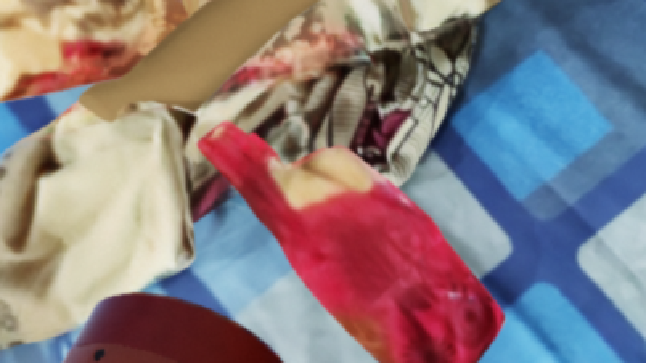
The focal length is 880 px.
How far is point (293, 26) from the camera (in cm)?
60.0
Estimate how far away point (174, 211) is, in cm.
56.2
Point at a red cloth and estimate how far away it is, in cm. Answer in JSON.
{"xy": [445, 331], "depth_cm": 53.0}
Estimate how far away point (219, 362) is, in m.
0.212
